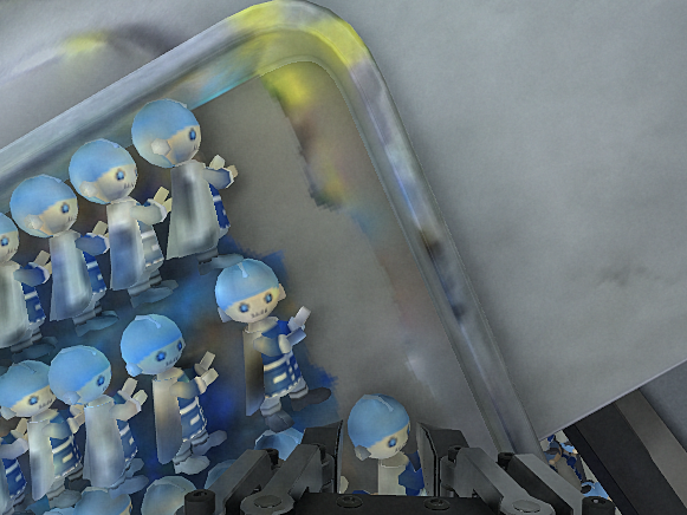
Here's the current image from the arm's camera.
farthest of the surface at <66, 359> and the surface at <192, 504> - The surface at <66, 359>.
the surface at <148, 434> distance from viewpoint - 27.1 cm.
depth reading for the surface at <635, 494> - 55.3 cm.
closest between the surface at <376, 122> and the surface at <494, 441> - The surface at <376, 122>.
depth to the surface at <201, 89> - 22.0 cm.
range the surface at <635, 494> to the surface at <201, 89> - 54.8 cm.
